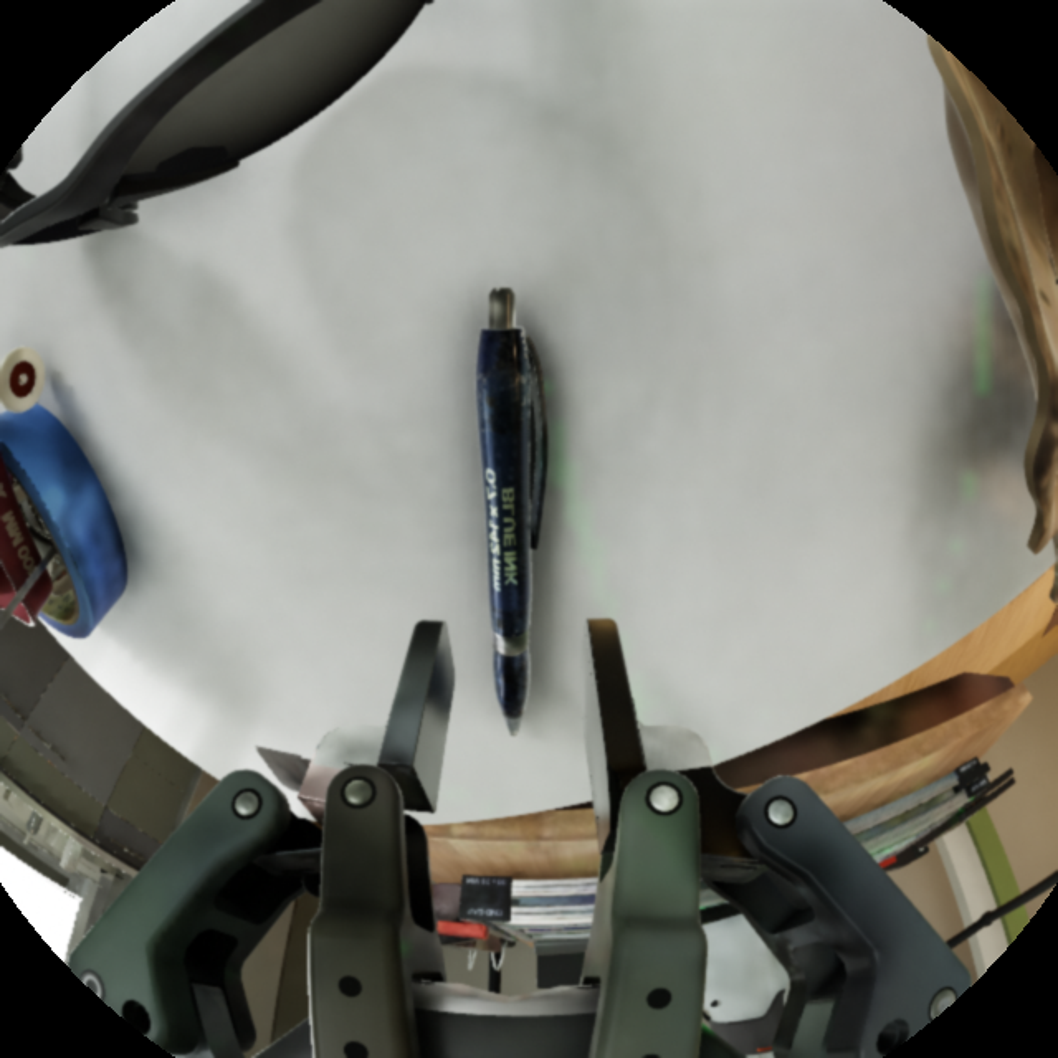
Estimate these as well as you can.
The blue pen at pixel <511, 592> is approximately 0.013 m in width.
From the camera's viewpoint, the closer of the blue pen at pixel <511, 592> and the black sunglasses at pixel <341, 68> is the black sunglasses.
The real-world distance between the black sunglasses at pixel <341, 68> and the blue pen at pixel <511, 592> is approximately 0.119 m.
